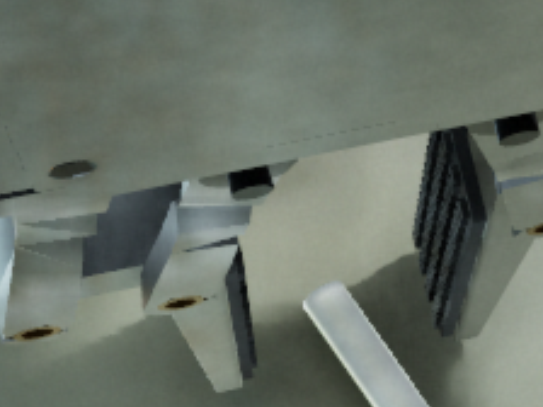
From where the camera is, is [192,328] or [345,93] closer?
[345,93]

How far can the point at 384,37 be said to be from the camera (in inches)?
6.70

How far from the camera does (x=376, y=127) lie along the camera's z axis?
19.3cm

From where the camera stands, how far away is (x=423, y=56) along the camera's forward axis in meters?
0.177

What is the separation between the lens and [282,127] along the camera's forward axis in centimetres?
18.7

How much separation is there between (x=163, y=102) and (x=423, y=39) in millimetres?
23

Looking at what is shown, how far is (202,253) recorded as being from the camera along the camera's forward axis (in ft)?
0.785

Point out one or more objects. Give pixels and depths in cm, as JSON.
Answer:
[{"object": "loose white sleeve", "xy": [379, 364], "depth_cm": 34.4}]

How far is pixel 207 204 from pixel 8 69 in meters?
0.067

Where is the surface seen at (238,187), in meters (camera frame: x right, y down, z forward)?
(-0.003, -0.002, 0.206)

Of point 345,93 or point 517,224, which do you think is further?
point 517,224

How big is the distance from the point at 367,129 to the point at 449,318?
0.139 metres

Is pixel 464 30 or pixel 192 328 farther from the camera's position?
pixel 192 328

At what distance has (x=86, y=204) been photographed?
0.696ft

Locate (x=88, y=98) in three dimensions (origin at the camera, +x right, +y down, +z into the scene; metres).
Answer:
(-0.015, -0.009, 0.170)

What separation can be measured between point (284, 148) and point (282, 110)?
1.1cm

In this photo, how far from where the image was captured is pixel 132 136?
182 mm

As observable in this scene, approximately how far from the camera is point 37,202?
0.636 feet
